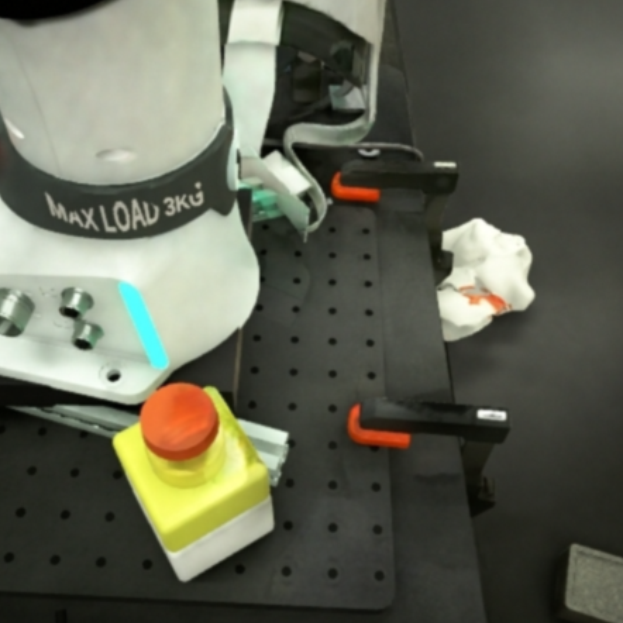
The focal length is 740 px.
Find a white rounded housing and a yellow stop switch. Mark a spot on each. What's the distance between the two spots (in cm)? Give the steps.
White rounded housing: pixel (312, 2), depth ≈ 48.1 cm
Yellow stop switch: pixel (207, 461), depth ≈ 36.1 cm
Difference across the image ≈ 27.4 cm
Depth difference = 48.1 − 36.1 = 12.0 cm
Total distance = √(difference across the image² + depth difference²) = √(27.4² + 12.0²) = 29.9 cm
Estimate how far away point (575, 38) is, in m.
1.029
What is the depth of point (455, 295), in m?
0.680
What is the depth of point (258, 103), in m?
0.534
